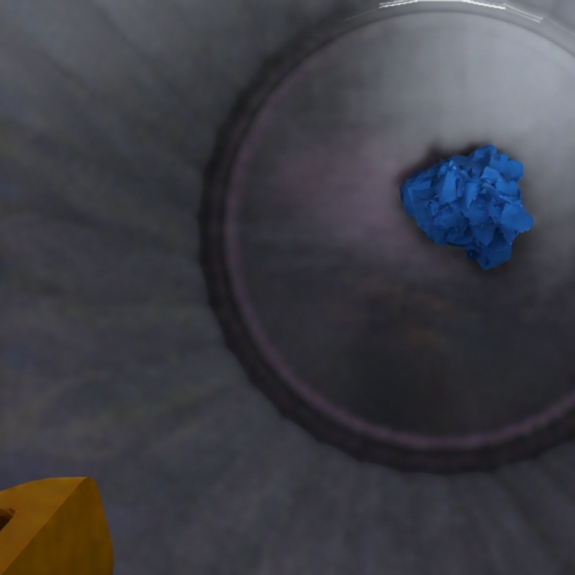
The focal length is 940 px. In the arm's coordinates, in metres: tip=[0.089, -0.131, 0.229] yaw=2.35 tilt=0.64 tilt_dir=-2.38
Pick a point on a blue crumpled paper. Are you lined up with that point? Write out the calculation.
Blue crumpled paper: at (485, 184)
Going straight down, the gripper lands at: (375, 377)
Offset right in the image ≈ 0.042 m
Offset up in the image ≈ 0.072 m
Image right, in the arm's axes = (cos(yaw), sin(yaw)) = (cos(2.35), sin(2.35)) = (-0.703, 0.711)
Image up, in the arm's axes = (-sin(yaw), cos(yaw)) = (-0.711, -0.703)
Move = offset right × image right + offset up × image up = 0.042 × (-0.703, 0.711) + 0.072 × (-0.711, -0.703) = (-0.081, -0.021) m
Goal = tip + move = (0.089, -0.131) + (-0.081, -0.021) = (0.008, -0.152) m
Length of the move = √((-0.081)² + (-0.021)²) = 0.084 m
Lined up (within 0.02 m)? 0.084 ≥ 0.02, so no
